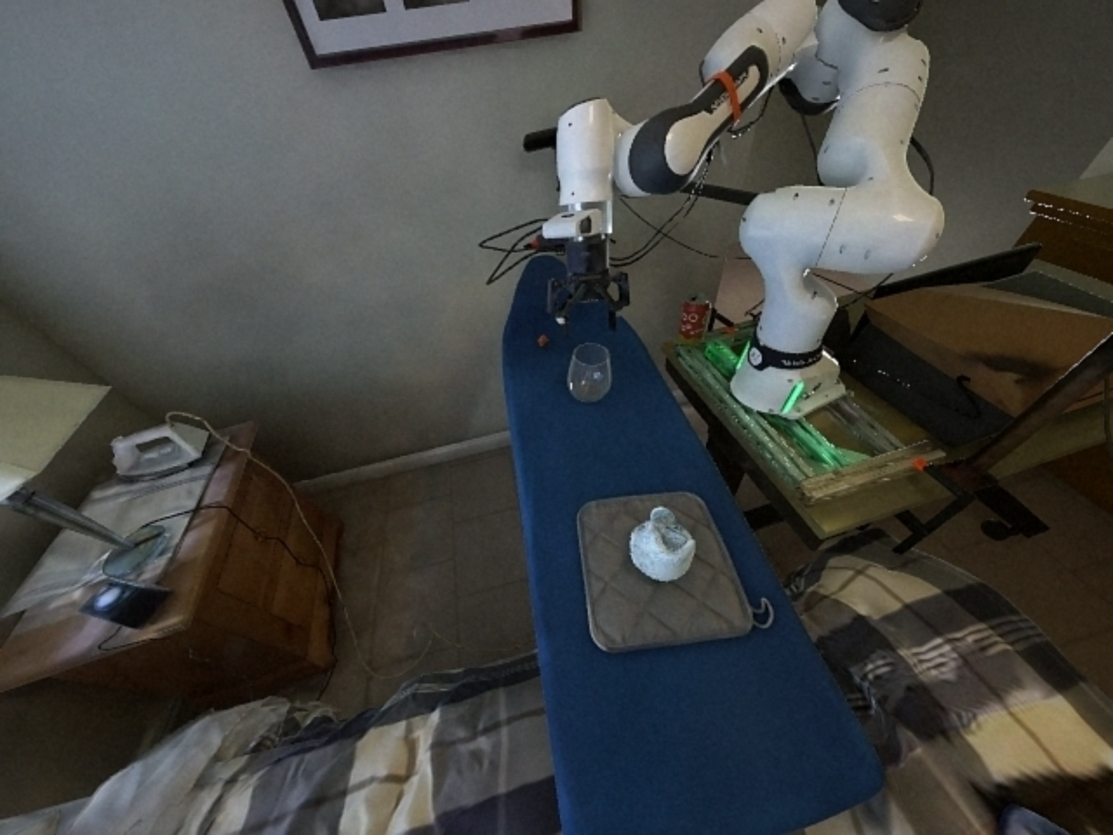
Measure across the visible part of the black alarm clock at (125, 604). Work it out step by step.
Real span ~ 9.7 cm
Edge pixels: (120, 626), (132, 579)
Span in the image = sqrt((132 - 120)**2 + (626 - 579)**2) = 49 px
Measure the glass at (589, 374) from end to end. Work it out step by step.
Real span ~ 11.9 cm
Edge pixels: (589, 343), (589, 401)
Span in the image = 401 - 343 = 58 px
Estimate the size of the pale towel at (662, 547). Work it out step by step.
Real span ~ 8.1 cm
Edge pixels: (640, 570), (683, 527)
Span in the image = sqrt((683 - 640)**2 + (570 - 527)**2) = 61 px
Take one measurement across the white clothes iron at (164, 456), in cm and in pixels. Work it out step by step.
Real span ~ 15.0 cm
Edge pixels: (155, 426), (170, 476)
Span in the image = sqrt((170 - 155)**2 + (476 - 426)**2) = 52 px
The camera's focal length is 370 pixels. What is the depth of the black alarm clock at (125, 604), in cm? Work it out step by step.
Depth = focal length * real span / span in the image = 370 * 9.7 / 49 = 73.2 cm
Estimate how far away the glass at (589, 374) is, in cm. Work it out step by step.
Depth = focal length * real span / span in the image = 370 * 11.9 / 58 = 75.9 cm
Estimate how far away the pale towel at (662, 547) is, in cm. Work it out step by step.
Depth = focal length * real span / span in the image = 370 * 8.1 / 61 = 49.1 cm
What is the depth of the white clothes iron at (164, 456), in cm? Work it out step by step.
Depth = focal length * real span / span in the image = 370 * 15.0 / 52 = 106.7 cm
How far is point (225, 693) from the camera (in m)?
1.159
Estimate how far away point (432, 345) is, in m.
1.426
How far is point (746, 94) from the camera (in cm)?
54.0
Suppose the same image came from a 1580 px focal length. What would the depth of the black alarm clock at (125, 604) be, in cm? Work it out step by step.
Depth = focal length * real span / span in the image = 1580 * 9.7 / 49 = 312.8 cm
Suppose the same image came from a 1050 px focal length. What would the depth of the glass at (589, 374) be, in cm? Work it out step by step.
Depth = focal length * real span / span in the image = 1050 * 11.9 / 58 = 215.4 cm
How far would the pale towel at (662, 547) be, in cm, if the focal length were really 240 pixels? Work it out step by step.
Depth = focal length * real span / span in the image = 240 * 8.1 / 61 = 31.9 cm
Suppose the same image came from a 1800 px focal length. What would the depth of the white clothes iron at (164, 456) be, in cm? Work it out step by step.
Depth = focal length * real span / span in the image = 1800 * 15.0 / 52 = 519.2 cm
